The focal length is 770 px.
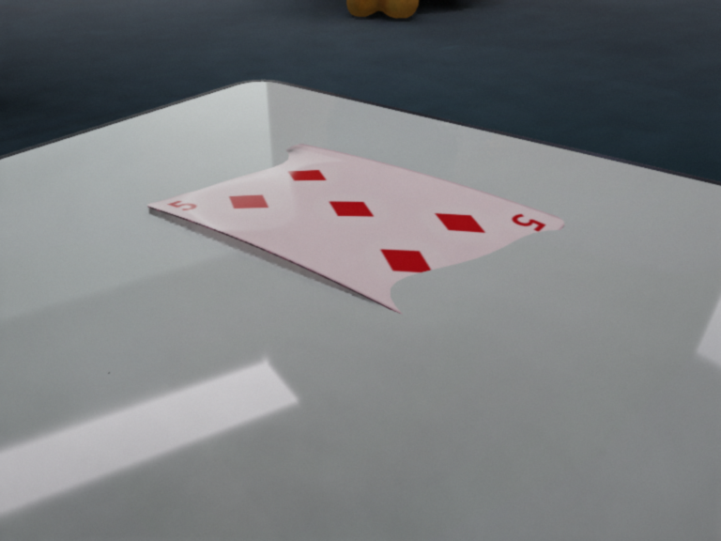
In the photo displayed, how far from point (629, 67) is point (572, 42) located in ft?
0.151

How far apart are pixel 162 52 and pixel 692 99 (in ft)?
0.746

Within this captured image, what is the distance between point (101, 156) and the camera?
0.225 meters

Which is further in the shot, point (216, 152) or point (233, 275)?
point (216, 152)

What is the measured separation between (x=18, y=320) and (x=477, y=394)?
0.089 metres

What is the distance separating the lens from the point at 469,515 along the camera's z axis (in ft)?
0.347

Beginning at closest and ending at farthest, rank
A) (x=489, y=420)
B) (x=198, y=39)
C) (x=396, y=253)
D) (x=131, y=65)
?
(x=489, y=420) < (x=396, y=253) < (x=131, y=65) < (x=198, y=39)

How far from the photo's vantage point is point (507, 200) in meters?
0.192

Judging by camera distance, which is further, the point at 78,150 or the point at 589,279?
the point at 78,150

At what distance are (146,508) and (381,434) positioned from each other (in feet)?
0.119

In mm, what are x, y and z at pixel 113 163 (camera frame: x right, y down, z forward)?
(-70, -30, 220)

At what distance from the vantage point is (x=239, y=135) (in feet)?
0.785

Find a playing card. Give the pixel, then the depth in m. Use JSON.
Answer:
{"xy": [439, 224], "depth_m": 0.181}

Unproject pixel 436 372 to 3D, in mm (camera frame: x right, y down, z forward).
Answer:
(13, 18, 134)

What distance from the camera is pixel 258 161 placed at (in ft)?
0.724

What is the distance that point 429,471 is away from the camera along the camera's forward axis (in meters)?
0.113

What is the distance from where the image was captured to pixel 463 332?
144 mm

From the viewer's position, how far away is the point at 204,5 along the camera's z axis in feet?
1.478
